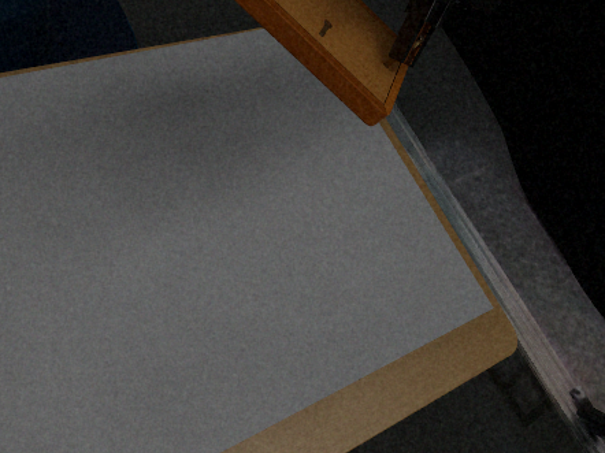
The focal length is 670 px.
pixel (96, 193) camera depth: 774 mm
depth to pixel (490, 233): 1796 mm
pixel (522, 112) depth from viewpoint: 1907 mm
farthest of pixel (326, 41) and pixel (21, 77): pixel (21, 77)
